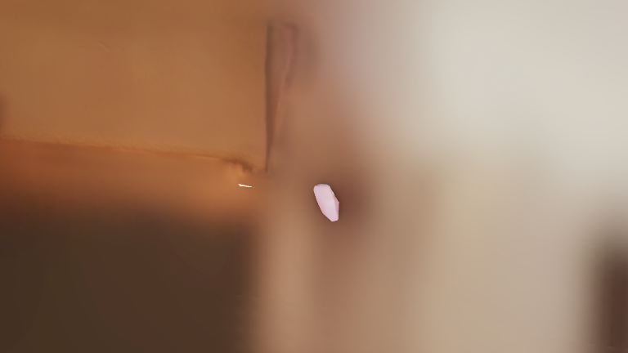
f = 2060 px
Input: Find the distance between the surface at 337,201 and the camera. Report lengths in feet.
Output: 12.1 ft
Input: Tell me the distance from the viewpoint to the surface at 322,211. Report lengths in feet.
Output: 12.2 ft
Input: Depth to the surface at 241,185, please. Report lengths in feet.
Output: 12.3 ft
